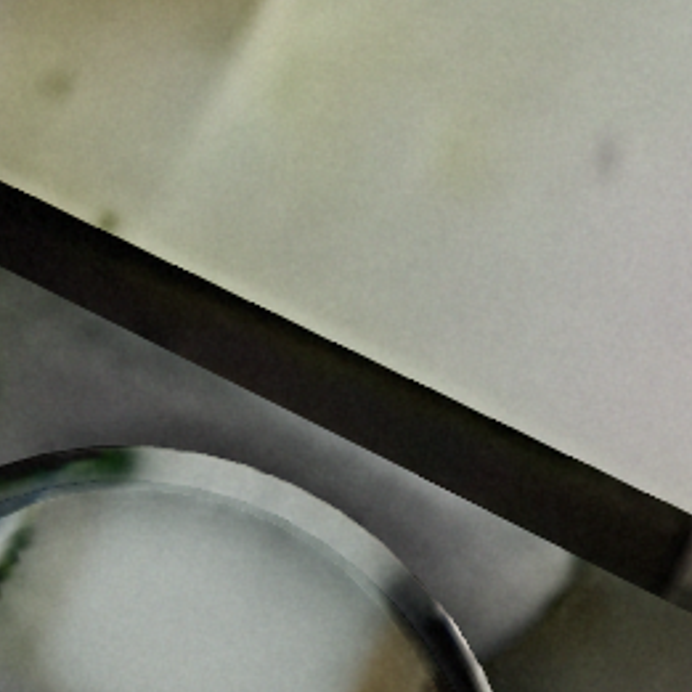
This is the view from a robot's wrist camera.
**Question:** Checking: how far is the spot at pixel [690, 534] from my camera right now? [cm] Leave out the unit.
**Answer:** 18.9

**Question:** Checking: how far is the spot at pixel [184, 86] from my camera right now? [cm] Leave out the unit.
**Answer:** 17.5

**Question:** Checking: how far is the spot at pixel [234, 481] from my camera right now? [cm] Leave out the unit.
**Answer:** 19.8

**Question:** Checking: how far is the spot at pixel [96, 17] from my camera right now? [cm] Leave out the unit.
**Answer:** 17.4

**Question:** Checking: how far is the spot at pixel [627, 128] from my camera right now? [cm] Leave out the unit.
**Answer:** 17.6

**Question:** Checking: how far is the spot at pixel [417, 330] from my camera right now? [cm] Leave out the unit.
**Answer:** 18.0

